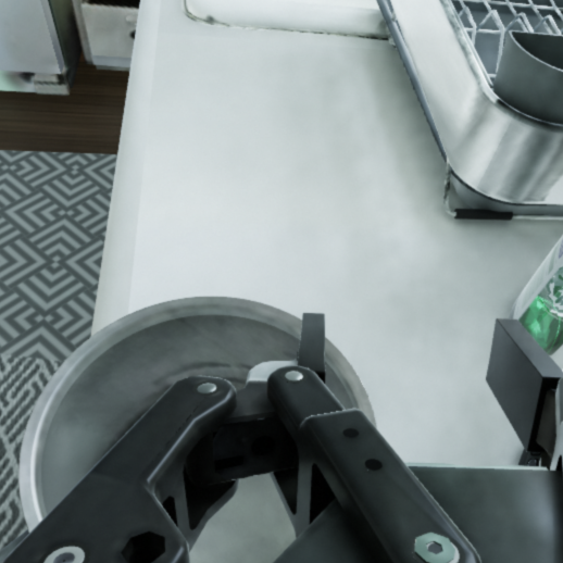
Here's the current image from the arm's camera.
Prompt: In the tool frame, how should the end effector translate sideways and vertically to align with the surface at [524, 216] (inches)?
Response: The alignment correction needed for the surface at [524, 216] in the gripper's frame is 6.1 in to the right and 1.1 in down.

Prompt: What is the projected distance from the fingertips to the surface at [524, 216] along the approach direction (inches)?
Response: The surface at [524, 216] is 12.6 in ahead.

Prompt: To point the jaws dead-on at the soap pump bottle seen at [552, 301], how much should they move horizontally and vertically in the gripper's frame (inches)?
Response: In the tool frame, pointing the fingers straight at the soap pump bottle seen at [552, 301] calls for a shift of 4.8 in to the right and 2.0 in down.

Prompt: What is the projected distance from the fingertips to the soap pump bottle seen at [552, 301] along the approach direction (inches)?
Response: The soap pump bottle seen at [552, 301] is 6.6 in ahead.

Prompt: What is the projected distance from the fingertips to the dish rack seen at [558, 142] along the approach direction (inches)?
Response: The dish rack seen at [558, 142] is 9.0 in ahead.

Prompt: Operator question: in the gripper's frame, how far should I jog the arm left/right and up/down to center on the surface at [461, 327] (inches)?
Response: The in-plane displacement from the gripper axis to the surface at [461, 327] amounts to 3.1 in to the right and 3.5 in down.

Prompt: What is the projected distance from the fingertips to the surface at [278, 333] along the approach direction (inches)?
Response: The surface at [278, 333] is 4.4 in ahead.

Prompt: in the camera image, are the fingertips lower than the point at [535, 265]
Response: Yes.

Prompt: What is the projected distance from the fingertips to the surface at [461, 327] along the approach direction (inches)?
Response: The surface at [461, 327] is 8.4 in ahead.

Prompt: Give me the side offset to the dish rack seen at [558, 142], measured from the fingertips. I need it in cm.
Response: Just about 13.4 cm to the right.

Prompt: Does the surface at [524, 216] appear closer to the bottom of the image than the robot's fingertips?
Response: No.

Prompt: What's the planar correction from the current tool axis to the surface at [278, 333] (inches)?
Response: Aligning the claw with the surface at [278, 333] in gripper coordinates takes 2.0 in to the left and 1.8 in down.

